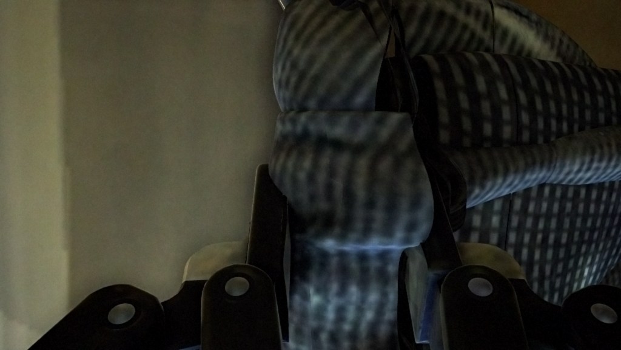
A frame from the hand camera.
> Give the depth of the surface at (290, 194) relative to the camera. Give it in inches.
It's about 5 inches away.
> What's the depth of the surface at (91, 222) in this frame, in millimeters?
124 millimeters from the camera.
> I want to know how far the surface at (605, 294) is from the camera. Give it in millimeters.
94 millimeters or so.
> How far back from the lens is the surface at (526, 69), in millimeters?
Somewhere near 153 millimeters.
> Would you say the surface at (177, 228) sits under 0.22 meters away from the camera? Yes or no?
Yes.
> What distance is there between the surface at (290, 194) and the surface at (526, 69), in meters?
Roughly 0.08 meters in a straight line.
